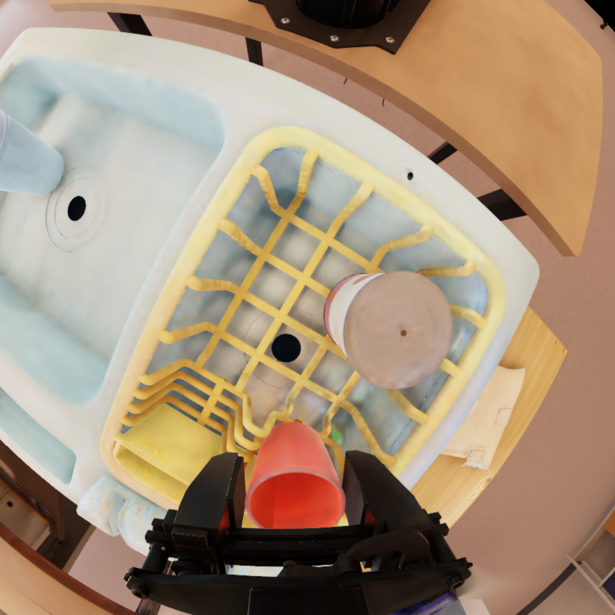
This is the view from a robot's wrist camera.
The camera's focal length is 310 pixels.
Given 8 centimetres, is the light blue cup at (x=23, y=161) nearer the camera than that? Return a boolean. -> False
Who's closer to the camera, the tomato can at (x=364, y=320) or point (x=236, y=366)? -> It looks like the tomato can at (x=364, y=320) is nearer.
When you look at this picture and think about how far things are from the camera, which would you say is nearer, point (x=529, y=95) or point (x=173, y=463)? -> Point (x=173, y=463) sits closer.
How much distance separates the camera from point (x=140, y=589)? -> I'd say 4.7 centimetres.
quick check: point (x=521, y=383) or point (x=24, y=138) closer to cam? -> Point (x=24, y=138), it seems.
